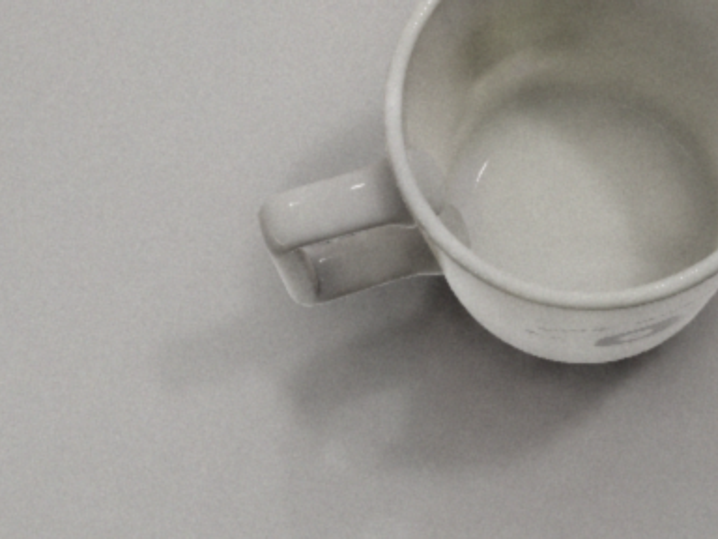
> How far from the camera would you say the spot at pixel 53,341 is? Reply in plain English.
Relative to the camera, the spot at pixel 53,341 sits at a depth of 693 mm.
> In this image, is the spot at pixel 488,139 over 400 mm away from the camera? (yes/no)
Yes
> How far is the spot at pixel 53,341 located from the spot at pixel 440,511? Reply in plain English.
The spot at pixel 53,341 and the spot at pixel 440,511 are 108 mm apart.
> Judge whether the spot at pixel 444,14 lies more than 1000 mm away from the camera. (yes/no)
No
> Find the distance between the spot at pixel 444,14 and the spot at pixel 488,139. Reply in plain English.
The distance of the spot at pixel 444,14 from the spot at pixel 488,139 is about 74 mm.
